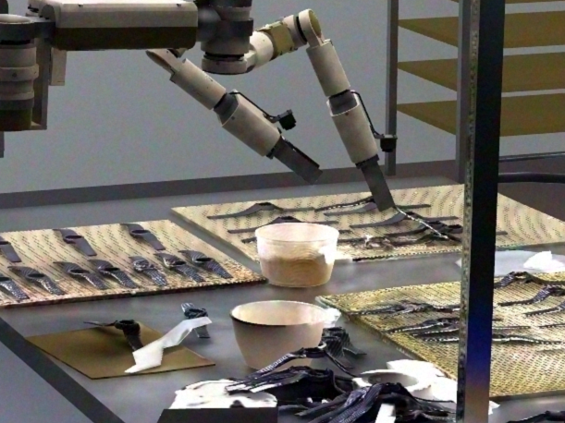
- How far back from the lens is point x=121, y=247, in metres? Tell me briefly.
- From where the picture was taken, point x=121, y=247 is about 4.98 metres away.
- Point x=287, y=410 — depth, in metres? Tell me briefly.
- Looking through the camera, point x=287, y=410 is about 4.03 metres away.
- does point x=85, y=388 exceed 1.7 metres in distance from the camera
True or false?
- true
